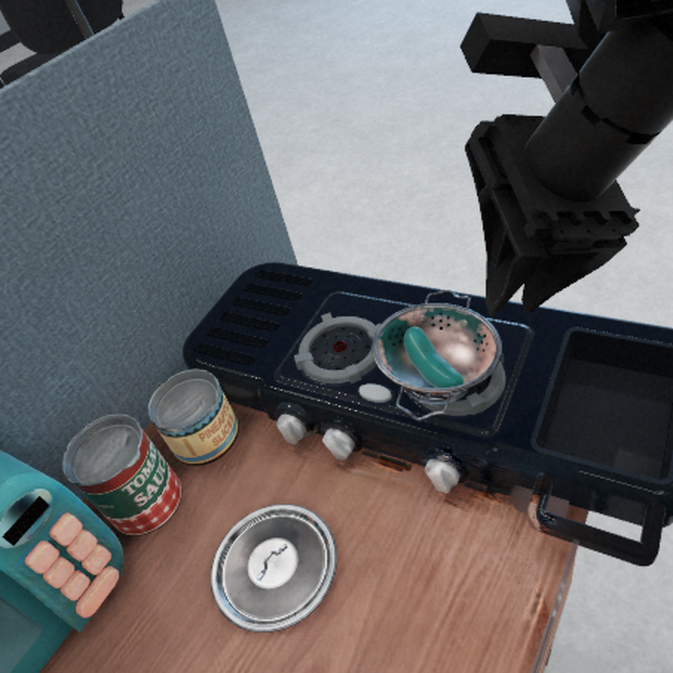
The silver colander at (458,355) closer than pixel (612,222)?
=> nope
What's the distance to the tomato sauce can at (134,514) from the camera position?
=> 487 millimeters
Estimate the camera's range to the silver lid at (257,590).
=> 451 millimeters
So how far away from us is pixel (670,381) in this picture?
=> 498 millimeters
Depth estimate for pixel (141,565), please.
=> 489 millimeters
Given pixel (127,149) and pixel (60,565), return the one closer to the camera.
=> pixel (60,565)
